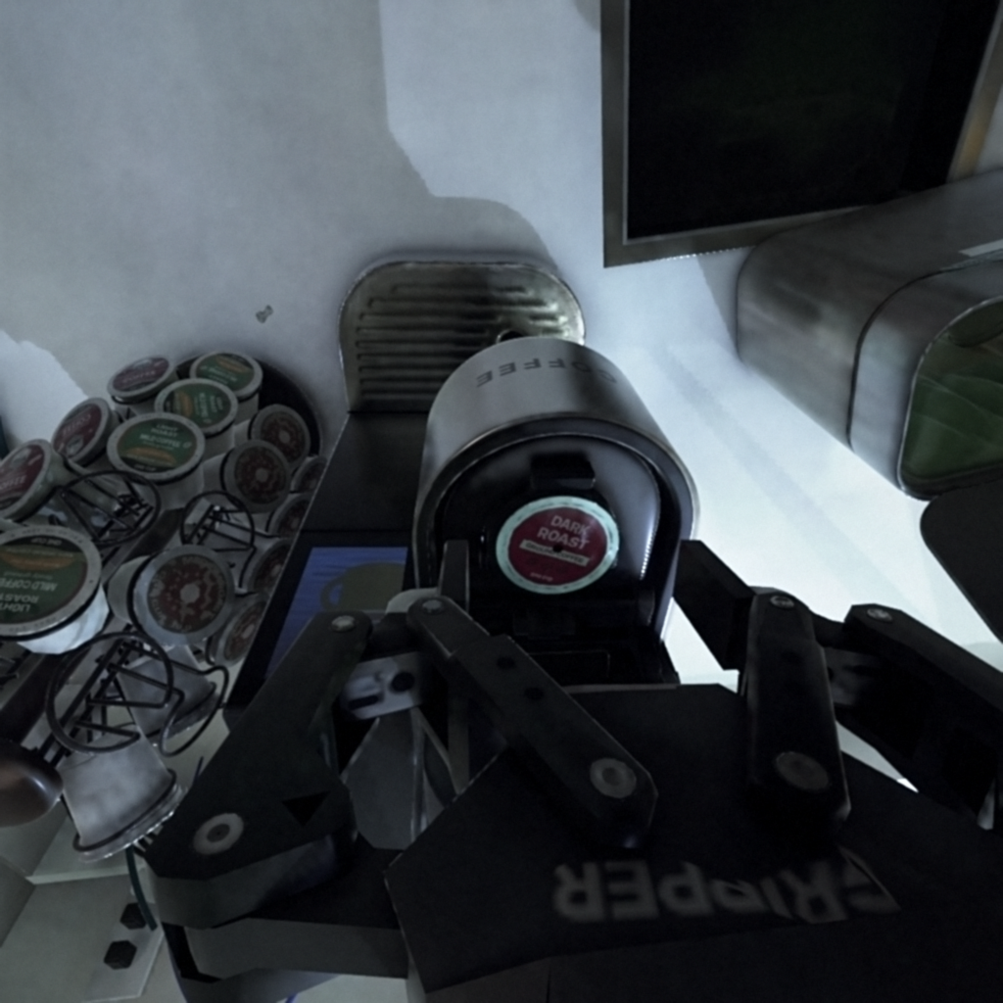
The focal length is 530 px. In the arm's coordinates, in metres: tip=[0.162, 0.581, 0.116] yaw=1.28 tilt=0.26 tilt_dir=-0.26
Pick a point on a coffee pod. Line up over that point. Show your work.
Coffee pod: at (261, 490)
Going straight down, the gripper lands at: (550, 487)
Gap right in the picture ≈ -0.174 m
Gap up in the picture ≈ -0.092 m
Picture right, in the arm's axes = (cos(yaw), sin(yaw)) = (cos(1.28), sin(1.28)) = (0.287, 0.958)
Picture up, in the arm's axes = (-sin(yaw), cos(yaw)) = (-0.958, 0.287)
Move = gap right * picture right + gap up * picture up = -0.174 * (0.287, 0.958) + (-0.092) * (-0.958, 0.287) = (0.038, -0.193) m
Goal = tip + move = (0.162, 0.581) + (0.038, -0.193) = (0.200, 0.388) m
Distance to move = sqrt(0.038^2 + (-0.193)^2) = 0.197 m
Lined up to begin with (within 0.02 m)? 0.197 >= 0.02, so no
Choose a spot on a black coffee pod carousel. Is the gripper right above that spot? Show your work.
Black coffee pod carousel: at (28, 774)
Going straight down, the gripper lands at: (550, 487)
Gap right in the picture ≈ -0.213 m
Gap up in the picture ≈ -0.111 m
Picture right, in the arm's axes = (cos(yaw), sin(yaw)) = (cos(1.28), sin(1.28)) = (0.287, 0.958)
Picture up, in the arm's axes = (-sin(yaw), cos(yaw)) = (-0.958, 0.287)
Move = gap right * picture right + gap up * picture up = -0.213 * (0.287, 0.958) + (-0.111) * (-0.958, 0.287) = (0.045, -0.236) m
Goal = tip + move = (0.162, 0.581) + (0.045, -0.236) = (0.207, 0.345) m
Distance to move = sqrt(0.045^2 + (-0.236)^2) = 0.240 m
Lined up (within 0.02 m)? 0.240 >= 0.02, so no
